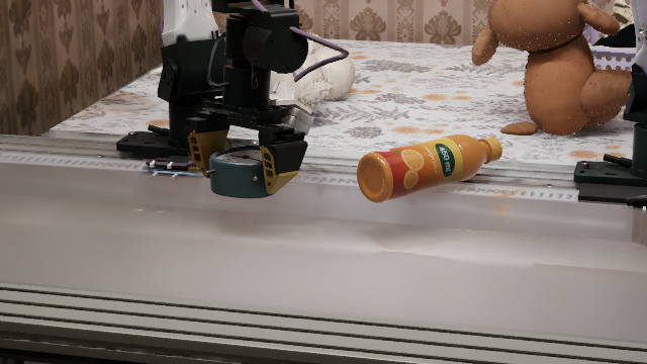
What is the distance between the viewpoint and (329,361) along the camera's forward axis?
4.038ft

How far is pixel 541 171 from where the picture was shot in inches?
69.02

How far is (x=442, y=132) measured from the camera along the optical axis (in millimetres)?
1923

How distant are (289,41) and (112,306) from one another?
0.393m

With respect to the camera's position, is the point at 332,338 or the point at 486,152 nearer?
the point at 332,338

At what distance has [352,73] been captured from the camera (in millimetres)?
2091

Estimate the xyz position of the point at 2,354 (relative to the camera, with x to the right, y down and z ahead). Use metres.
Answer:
(-0.338, 0.182, 1.431)

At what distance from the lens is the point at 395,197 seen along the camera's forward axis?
5.310ft

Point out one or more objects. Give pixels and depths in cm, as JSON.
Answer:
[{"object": "orange juice bottle", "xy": [393, 168], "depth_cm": 159.8}, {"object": "brown plush dog", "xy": [578, 93], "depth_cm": 186.0}]

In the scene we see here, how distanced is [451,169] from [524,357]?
47.2 cm

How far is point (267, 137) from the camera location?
1589 millimetres

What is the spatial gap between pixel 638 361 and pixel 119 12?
1.404m

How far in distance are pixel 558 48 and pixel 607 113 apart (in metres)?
0.126

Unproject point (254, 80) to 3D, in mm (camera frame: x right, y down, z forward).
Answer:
(-81, -119, 1585)

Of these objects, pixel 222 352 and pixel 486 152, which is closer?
pixel 222 352

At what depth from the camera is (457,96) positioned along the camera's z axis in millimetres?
2121

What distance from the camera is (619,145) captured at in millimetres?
1854

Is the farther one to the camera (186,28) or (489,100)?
(489,100)
